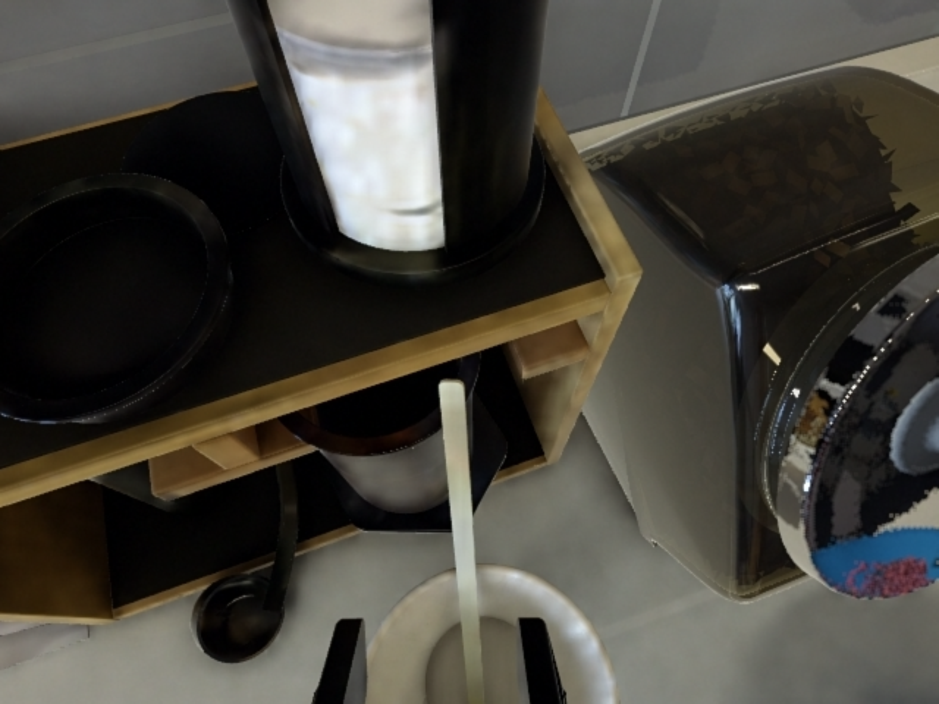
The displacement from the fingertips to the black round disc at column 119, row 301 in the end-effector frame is 89mm to the left, 79mm up and 38mm forward.
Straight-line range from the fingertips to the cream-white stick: 53mm.
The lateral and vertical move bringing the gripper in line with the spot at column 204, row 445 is 66mm to the left and 41mm up.
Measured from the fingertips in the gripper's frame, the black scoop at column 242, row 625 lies 110mm to the left, 108mm down and 134mm forward.
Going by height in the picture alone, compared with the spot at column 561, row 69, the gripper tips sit lower.
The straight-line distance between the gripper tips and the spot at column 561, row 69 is 241mm.
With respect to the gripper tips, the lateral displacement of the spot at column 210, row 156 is 75mm to the left.
